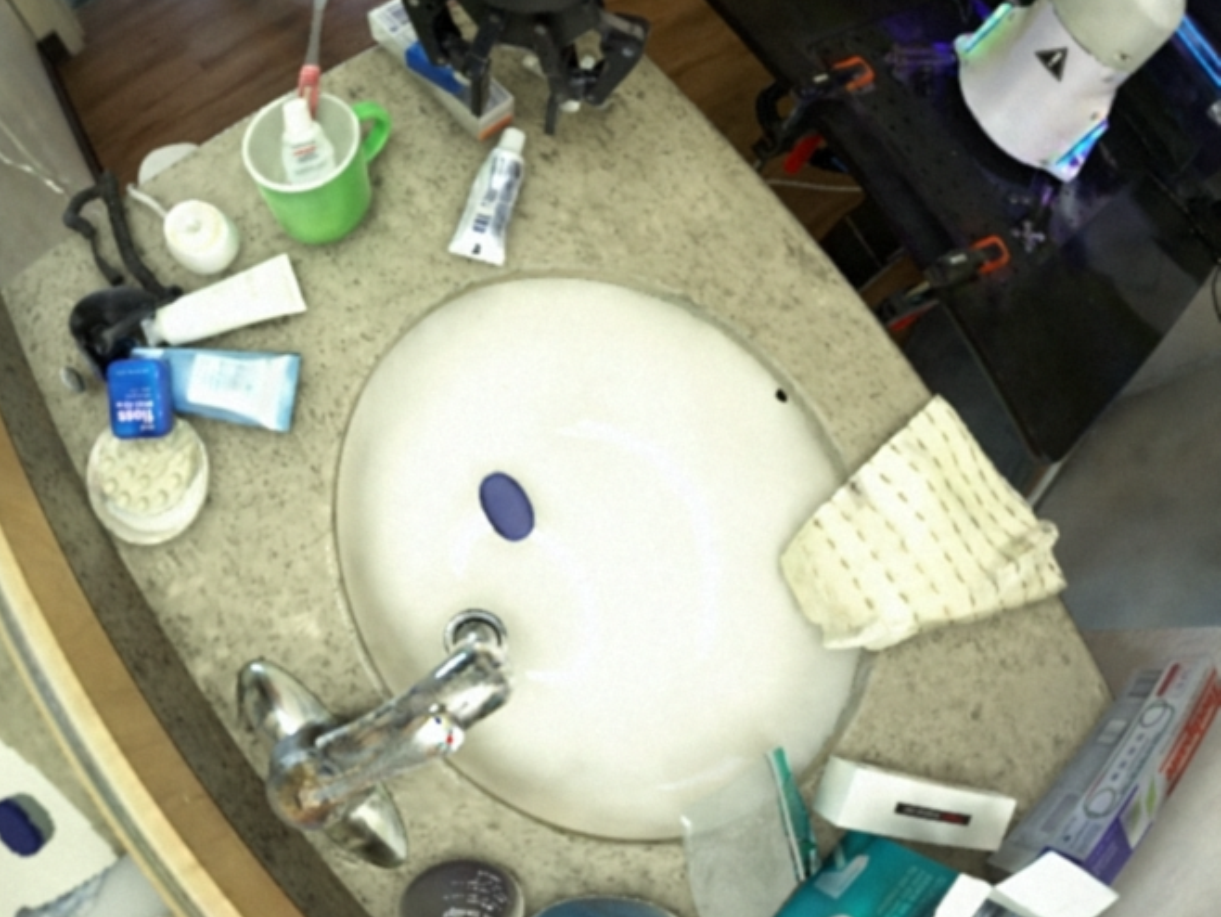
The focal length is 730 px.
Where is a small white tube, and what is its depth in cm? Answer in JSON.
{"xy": [488, 234], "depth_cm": 50.3}
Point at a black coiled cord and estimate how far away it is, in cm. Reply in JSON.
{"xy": [123, 240], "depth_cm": 48.1}
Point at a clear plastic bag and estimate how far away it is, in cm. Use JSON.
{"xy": [733, 838], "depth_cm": 39.5}
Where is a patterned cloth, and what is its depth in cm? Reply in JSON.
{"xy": [880, 576], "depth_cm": 45.0}
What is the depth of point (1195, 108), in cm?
61.1
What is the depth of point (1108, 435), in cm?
127.6
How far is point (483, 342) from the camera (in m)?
0.567
